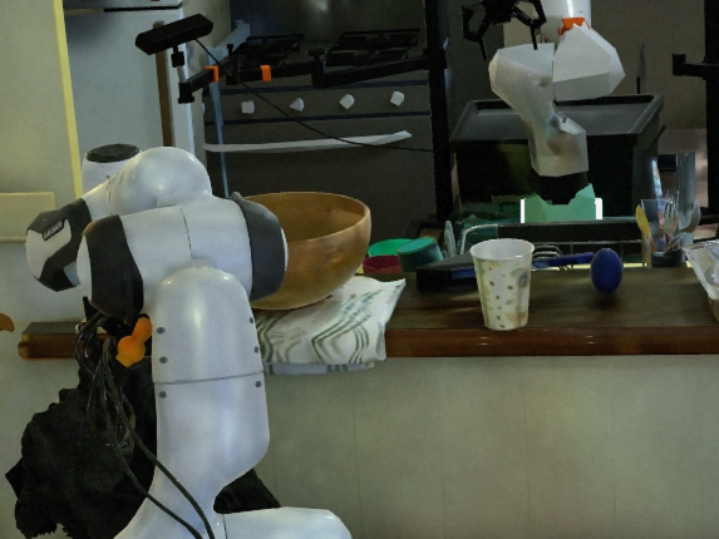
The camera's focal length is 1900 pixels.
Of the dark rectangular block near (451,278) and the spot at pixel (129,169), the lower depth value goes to the spot at pixel (129,169).
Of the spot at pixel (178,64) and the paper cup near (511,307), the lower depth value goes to the paper cup near (511,307).
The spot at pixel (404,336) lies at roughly 2.69 m from the camera.
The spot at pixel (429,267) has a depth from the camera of 2.83 m.
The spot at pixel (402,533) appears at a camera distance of 2.86 m.
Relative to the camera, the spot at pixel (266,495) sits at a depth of 2.63 m.
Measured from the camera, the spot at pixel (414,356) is 2.69 m away.
